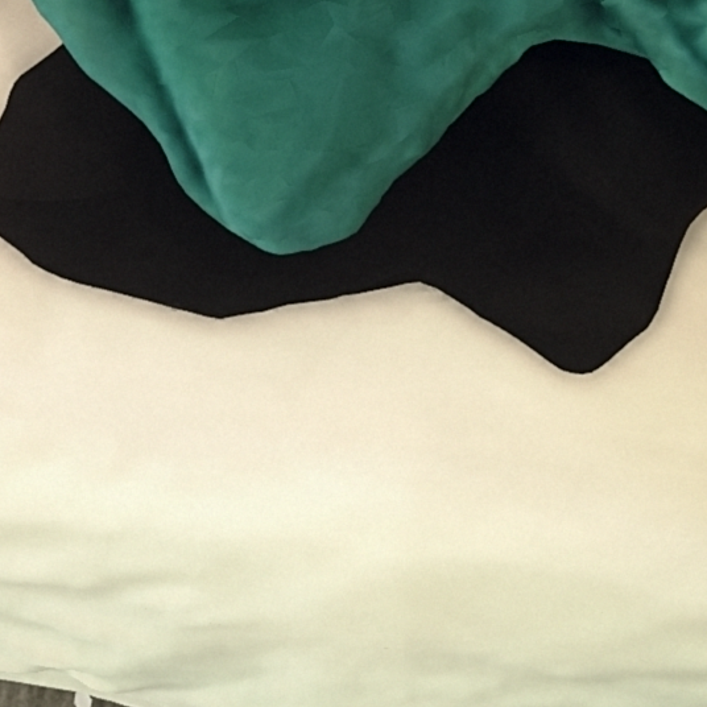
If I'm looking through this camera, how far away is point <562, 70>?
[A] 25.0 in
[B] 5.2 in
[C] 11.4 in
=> [A] 25.0 in
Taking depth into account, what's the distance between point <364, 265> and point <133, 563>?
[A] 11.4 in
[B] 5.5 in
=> [B] 5.5 in
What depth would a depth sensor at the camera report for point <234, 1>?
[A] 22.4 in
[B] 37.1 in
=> [A] 22.4 in
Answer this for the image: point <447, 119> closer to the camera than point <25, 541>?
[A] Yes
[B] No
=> [A] Yes
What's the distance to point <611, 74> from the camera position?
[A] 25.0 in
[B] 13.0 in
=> [A] 25.0 in
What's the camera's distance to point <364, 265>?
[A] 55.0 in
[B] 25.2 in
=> [B] 25.2 in
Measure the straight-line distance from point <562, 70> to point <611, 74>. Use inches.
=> 0.6 in.
